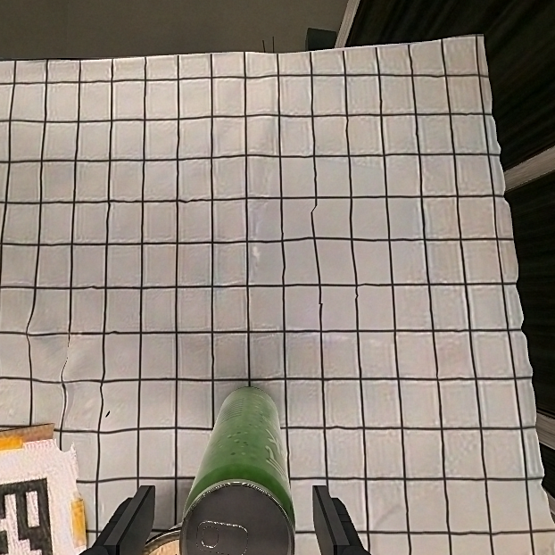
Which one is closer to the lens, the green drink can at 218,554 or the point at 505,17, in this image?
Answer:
The green drink can at 218,554 is the nearer one.
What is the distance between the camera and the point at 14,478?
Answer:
It's roughly 22cm from the lens.
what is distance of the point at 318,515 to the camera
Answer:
Its depth is about 13cm.
